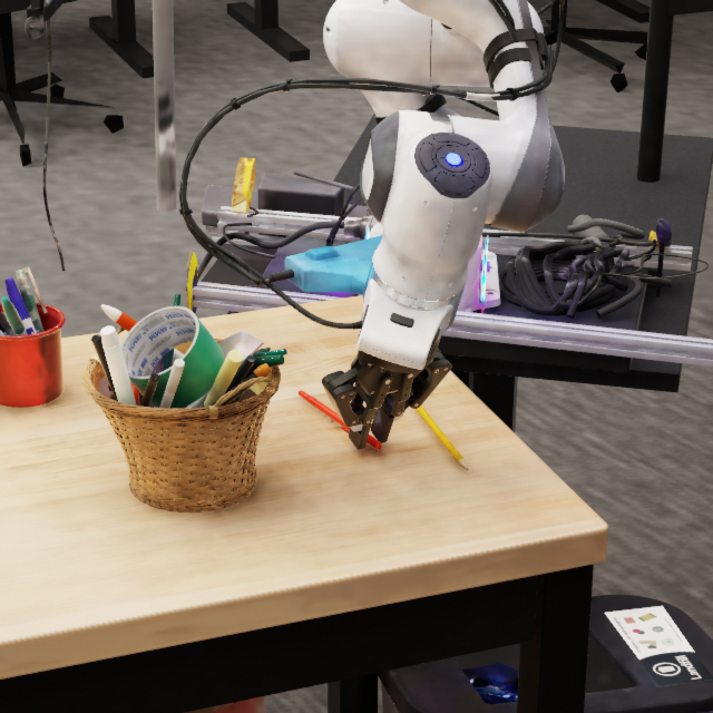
Prompt: What's the distance from my viewpoint to the wicker basket at (153,441) (meters)? Tell me briefly.
Response: 1.86 metres, roughly.

Prompt: How far into the scene is the white tube at (127,392), counting from the camera (meters)? Tell me briefly.
Response: 1.85 metres.

Prompt: How far back from the lens is the spot at pixel (246,703) (meters)? Tell me briefly.
Response: Looks like 2.24 metres.

